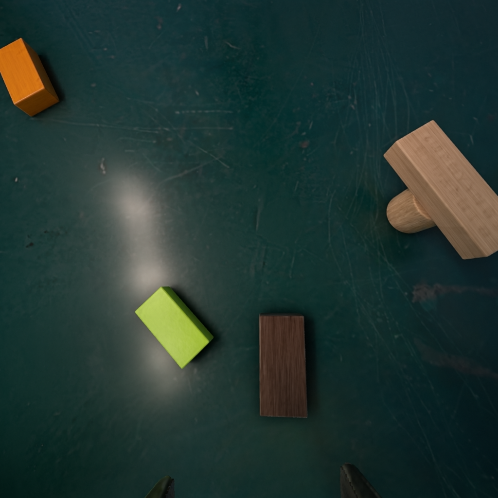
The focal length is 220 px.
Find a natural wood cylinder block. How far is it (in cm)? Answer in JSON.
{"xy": [406, 203], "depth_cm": 13.8}
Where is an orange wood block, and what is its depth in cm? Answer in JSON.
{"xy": [16, 64], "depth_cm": 18.5}
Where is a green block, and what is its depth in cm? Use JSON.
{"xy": [171, 328], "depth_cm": 14.6}
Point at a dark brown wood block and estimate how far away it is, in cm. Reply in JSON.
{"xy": [275, 393], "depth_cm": 13.5}
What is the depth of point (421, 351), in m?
0.146
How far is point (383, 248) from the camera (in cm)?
15.8
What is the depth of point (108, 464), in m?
0.148
